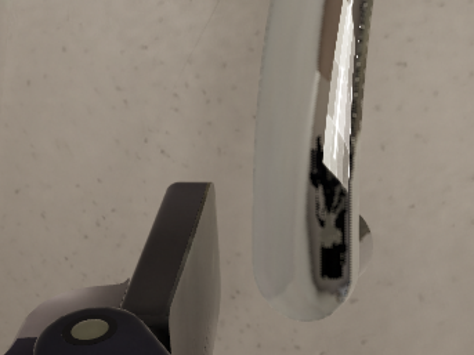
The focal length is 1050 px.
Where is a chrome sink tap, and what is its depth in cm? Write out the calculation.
Position in the image: (311, 196)
Opposite edges: (265, 24), (370, 32)
Apparent size = sqrt((370 - 265)**2 + (32 - 24)**2) = 105 px
Actual size ~ 2.5 cm
Depth = focal length * actual size / apparent size = 1050 * 2.5 / 105 = 25.0 cm
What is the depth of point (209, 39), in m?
0.399
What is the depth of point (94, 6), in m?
0.409
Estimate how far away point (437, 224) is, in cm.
39.3
